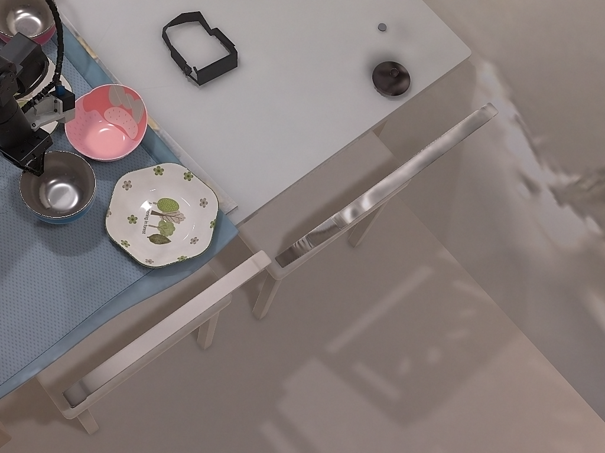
- how far away is the pink bowl at column 113, row 112 from the camera in this shot
Measure in centimeters.
= 144
- Quick one: how much further out is the spot at pixel column 305, row 211 than the blue bowl at column 58, row 197 in centimeters?
= 44
- How far away does the hexagonal white tree plate at column 146, row 199 sit from the point where this was shot in centimeters?
= 140
- I'd like the distance from the camera to the spot at pixel column 38, row 161. Measure in centimeters.
= 129
- How far does the spot at pixel column 158, row 302 lie from the point of view of this shot in centimeters?
= 164
